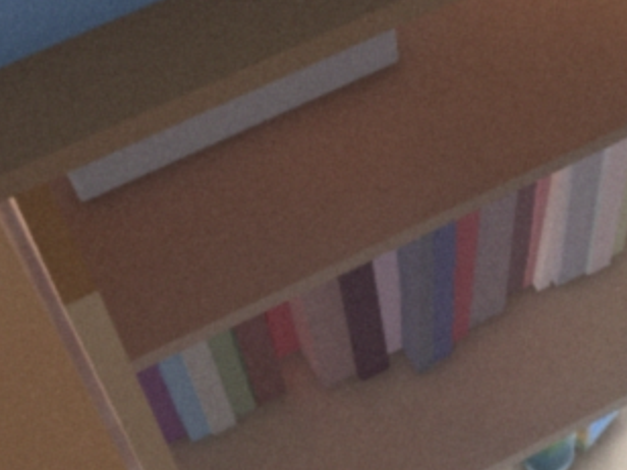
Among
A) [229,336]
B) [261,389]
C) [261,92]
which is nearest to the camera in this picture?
[261,92]

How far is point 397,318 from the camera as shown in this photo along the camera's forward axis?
4.132 feet

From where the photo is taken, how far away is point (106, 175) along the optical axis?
0.957m

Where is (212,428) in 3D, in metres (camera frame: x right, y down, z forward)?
(-0.085, 0.163, 1.263)

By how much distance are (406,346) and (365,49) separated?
37.6 cm

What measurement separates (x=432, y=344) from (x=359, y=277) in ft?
0.407

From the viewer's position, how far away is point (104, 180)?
0.959m

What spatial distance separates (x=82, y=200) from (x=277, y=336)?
354mm

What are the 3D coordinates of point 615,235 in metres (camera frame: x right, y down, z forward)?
(0.267, 0.000, 1.297)

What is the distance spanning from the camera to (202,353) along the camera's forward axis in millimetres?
1176

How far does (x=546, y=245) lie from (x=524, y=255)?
24mm

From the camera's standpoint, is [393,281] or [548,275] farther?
[548,275]

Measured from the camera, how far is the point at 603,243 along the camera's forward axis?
4.214 ft

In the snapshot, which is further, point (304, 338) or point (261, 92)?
point (304, 338)

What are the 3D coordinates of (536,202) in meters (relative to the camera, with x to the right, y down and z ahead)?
(0.186, -0.027, 1.228)

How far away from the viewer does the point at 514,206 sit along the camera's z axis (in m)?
1.192

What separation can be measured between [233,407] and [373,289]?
0.173 m

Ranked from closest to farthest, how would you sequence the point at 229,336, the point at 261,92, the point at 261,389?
the point at 261,92 < the point at 229,336 < the point at 261,389

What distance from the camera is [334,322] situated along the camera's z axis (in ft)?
3.987

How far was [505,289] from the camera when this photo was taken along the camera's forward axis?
1.280 m

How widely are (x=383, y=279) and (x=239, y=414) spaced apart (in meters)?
0.181

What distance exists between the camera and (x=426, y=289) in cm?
118.6
